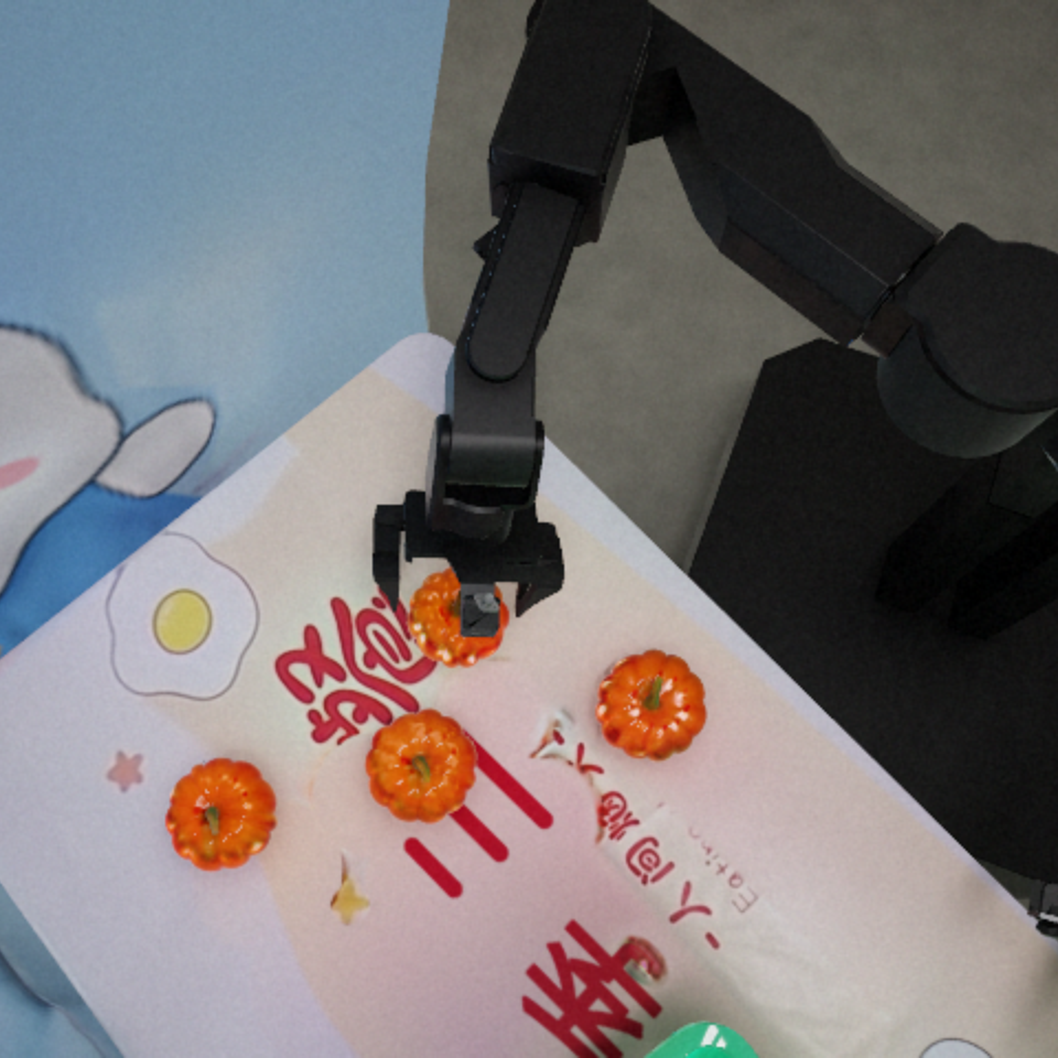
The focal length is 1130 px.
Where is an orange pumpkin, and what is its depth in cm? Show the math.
Location: (234, 805)
Opposite edges: (179, 857), (262, 775)
Apparent span = √((262 − 179)² + (857 − 775)²) = 117 px
Actual span ≈ 8.5 cm
Depth = focal length × actual span / apparent span = 1130 × 8.5 / 117 = 82.1 cm
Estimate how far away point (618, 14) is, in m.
0.81
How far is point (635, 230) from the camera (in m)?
1.93
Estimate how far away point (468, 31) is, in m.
2.08
